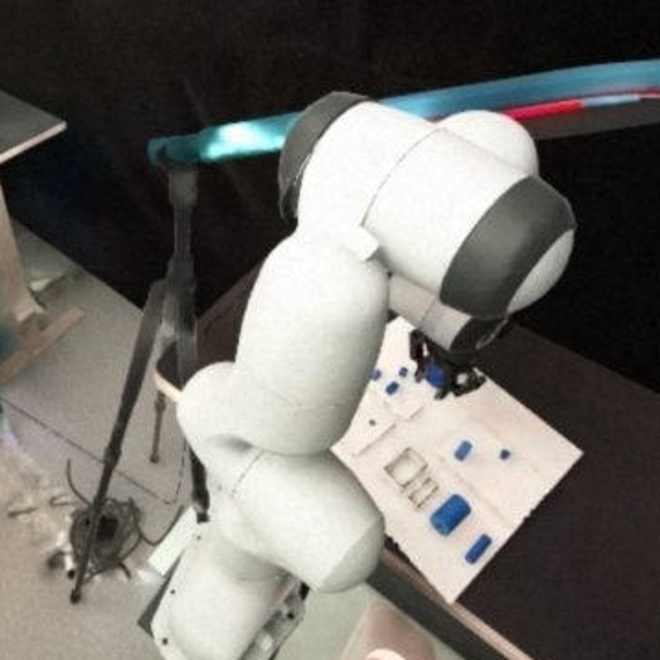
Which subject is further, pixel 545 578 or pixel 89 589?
pixel 89 589

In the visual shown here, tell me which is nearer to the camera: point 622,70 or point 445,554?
point 622,70

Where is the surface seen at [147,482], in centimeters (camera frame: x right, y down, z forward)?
(-64.4, 51.2, 190.0)

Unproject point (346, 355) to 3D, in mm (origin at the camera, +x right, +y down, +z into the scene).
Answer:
(7, 13, 393)

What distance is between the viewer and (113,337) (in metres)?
2.21

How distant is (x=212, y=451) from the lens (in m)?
0.56

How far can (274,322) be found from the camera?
0.39m

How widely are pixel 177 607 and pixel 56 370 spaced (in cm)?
160.4

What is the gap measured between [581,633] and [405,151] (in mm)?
819

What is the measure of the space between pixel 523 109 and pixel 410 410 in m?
0.61

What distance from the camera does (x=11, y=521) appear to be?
1.71 m

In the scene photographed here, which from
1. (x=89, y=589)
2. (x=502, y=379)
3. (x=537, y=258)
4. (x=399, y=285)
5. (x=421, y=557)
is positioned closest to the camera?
(x=537, y=258)

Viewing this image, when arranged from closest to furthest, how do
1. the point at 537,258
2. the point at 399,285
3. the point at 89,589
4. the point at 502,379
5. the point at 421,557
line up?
the point at 537,258 → the point at 399,285 → the point at 421,557 → the point at 502,379 → the point at 89,589

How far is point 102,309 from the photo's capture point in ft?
7.51

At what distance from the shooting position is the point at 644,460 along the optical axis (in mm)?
1151

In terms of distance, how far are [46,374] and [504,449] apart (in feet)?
5.65

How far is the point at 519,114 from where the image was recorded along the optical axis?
618mm

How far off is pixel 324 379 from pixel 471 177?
168 millimetres

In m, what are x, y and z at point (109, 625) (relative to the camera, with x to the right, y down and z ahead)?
(-0.655, 0.836, 1.636)

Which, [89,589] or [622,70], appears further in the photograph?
[89,589]

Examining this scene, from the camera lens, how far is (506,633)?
2.997 feet

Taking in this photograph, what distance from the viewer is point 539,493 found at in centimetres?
103.8

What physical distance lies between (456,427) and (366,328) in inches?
29.64
